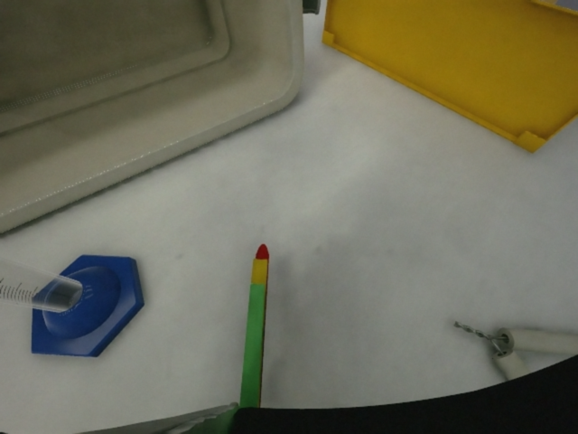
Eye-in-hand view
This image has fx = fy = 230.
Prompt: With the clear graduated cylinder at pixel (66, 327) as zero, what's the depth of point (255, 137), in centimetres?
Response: Around 8.4 centimeters, I think.

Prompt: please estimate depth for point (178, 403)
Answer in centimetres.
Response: It's 10.9 centimeters away.

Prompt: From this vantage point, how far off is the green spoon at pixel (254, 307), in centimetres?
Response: It's roughly 9.6 centimeters from the lens.

